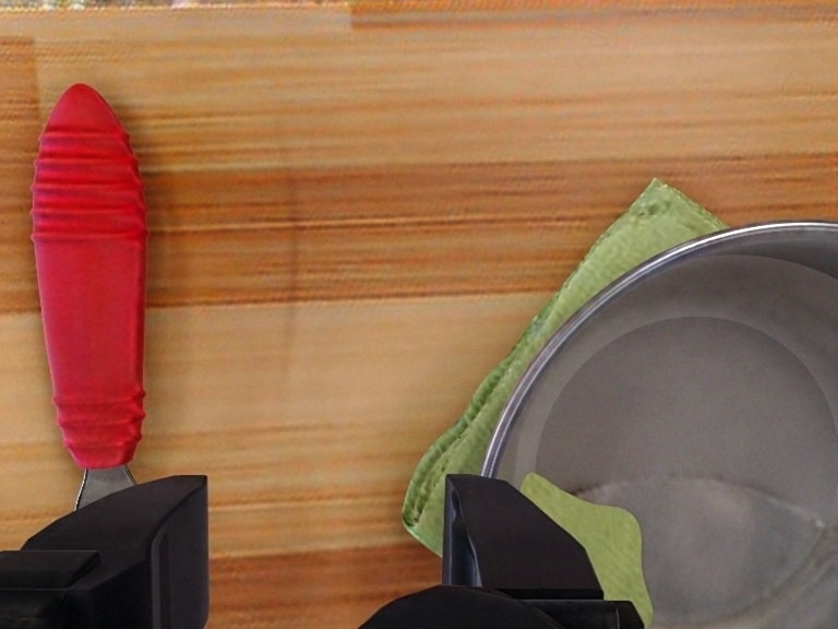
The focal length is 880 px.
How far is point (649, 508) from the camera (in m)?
0.21
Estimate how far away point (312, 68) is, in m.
0.20
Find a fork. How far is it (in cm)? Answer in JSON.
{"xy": [98, 246], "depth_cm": 18.8}
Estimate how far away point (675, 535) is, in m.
0.21
